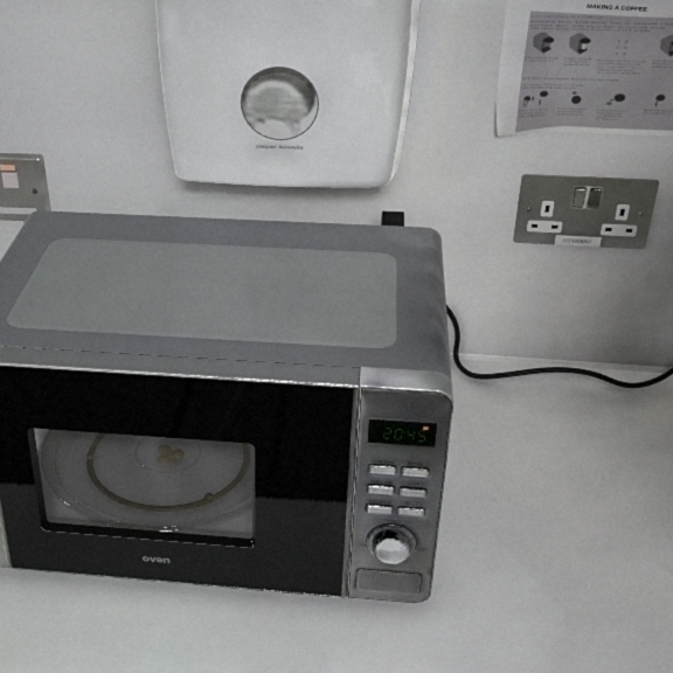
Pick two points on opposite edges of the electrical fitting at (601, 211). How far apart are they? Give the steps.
Real size ≈ 14.5 cm
Opposite edges: (517, 207), (651, 214)
Size in the image = sqrt((651 - 517)^2 + (214 - 207)^2) = 134 px
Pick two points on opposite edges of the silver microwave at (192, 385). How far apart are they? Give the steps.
Real size ≈ 36.9 cm
Opposite edges: (179, 583), (204, 217)
Size in the image = sqrt((204 - 179)^2 + (583 - 217)^2) = 367 px
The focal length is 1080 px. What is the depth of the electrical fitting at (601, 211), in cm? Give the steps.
Depth = focal length * real size / size in the image = 1080 * 14.5 / 134 = 116.9 cm
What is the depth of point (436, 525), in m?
0.941
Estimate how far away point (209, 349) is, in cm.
92.3
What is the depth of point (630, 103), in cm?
114.3
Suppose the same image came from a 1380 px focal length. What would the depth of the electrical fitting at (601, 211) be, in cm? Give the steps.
Depth = focal length * real size / size in the image = 1380 * 14.5 / 134 = 149.3 cm
